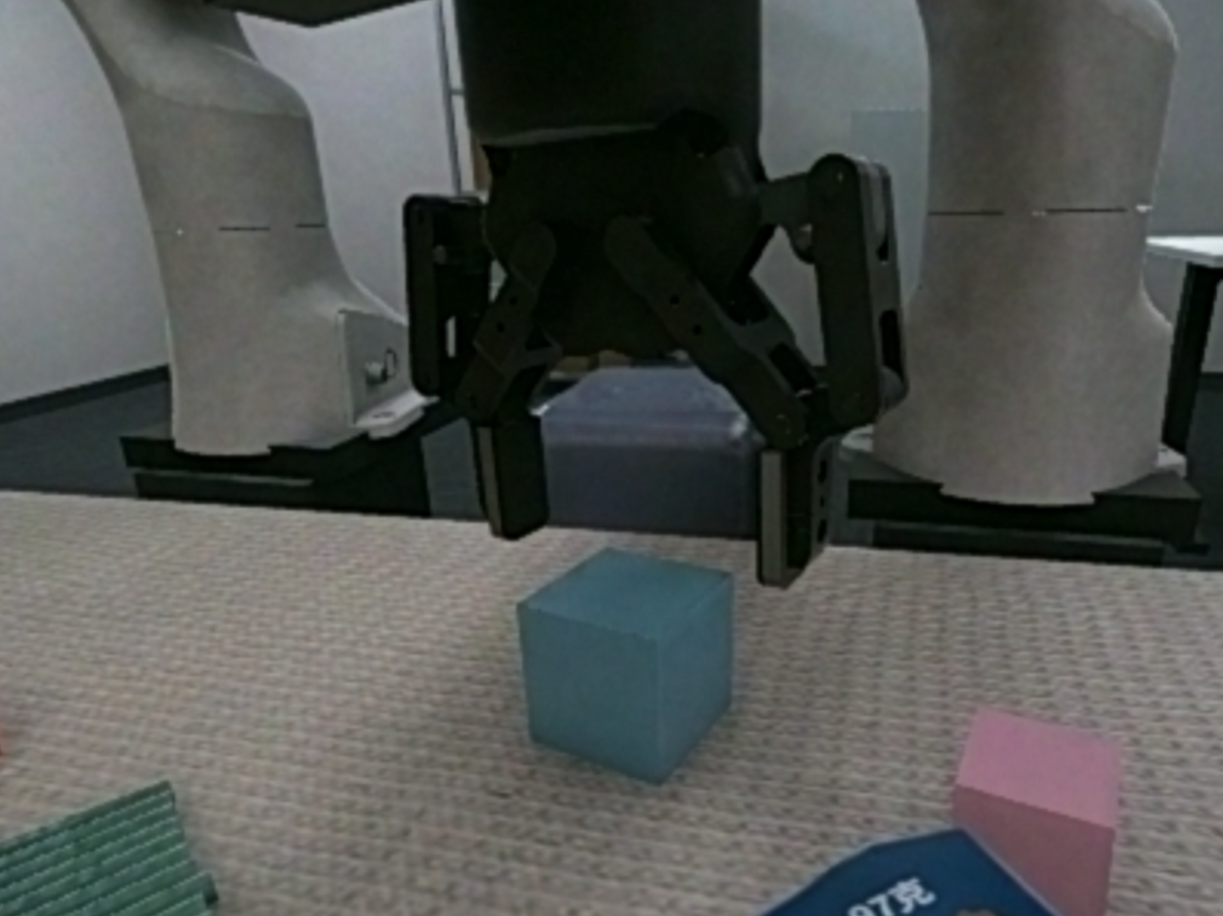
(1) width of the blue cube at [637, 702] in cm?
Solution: 7.1
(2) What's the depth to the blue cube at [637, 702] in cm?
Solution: 24.2
